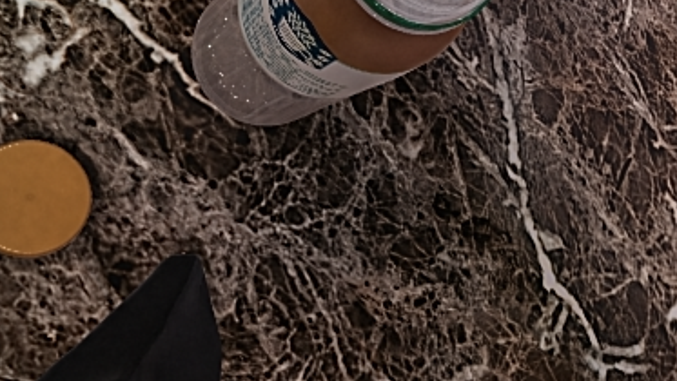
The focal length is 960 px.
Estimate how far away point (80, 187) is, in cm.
32.6
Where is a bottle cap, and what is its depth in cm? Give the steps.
Position in the image: (24, 182)
Edges: (34, 140), (34, 257)
Size in pixels = 257 - 140 = 117 px
True size ≈ 3.9 cm
Depth = focal length * true size / size in pixels = 960 * 3.9 / 117 = 32.0 cm
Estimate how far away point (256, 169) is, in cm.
36.3
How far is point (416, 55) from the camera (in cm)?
24.4
